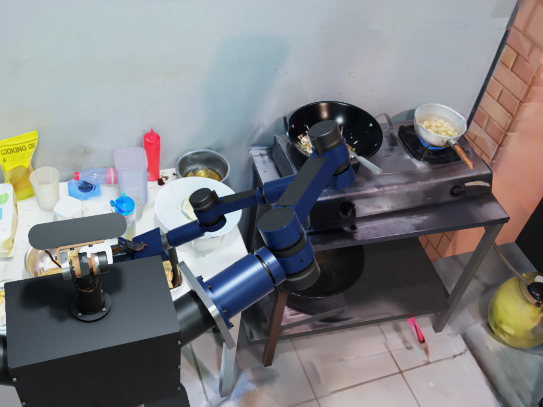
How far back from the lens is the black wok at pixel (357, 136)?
Roughly 2.08 m.
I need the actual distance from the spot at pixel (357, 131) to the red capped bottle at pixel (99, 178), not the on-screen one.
Roughly 0.89 m.
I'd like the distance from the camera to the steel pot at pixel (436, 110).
Roughly 2.20 m.
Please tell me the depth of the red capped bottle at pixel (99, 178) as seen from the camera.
Roughly 2.01 m.
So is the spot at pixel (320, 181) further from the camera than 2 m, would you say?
No.
